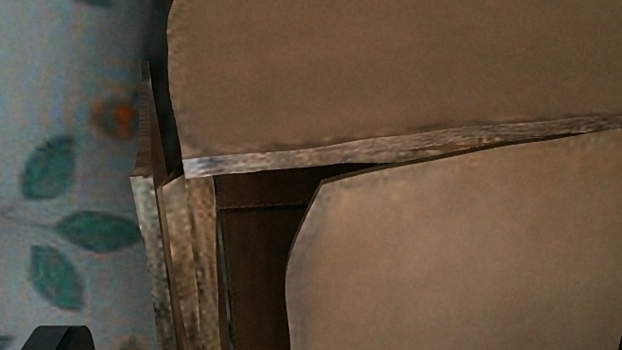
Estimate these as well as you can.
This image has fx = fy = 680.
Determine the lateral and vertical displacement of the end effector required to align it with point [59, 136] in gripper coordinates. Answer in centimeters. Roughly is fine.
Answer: left 14cm, then down 4cm
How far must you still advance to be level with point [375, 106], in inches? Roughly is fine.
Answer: approximately 4in
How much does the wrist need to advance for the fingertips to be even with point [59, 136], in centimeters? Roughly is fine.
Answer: approximately 23cm
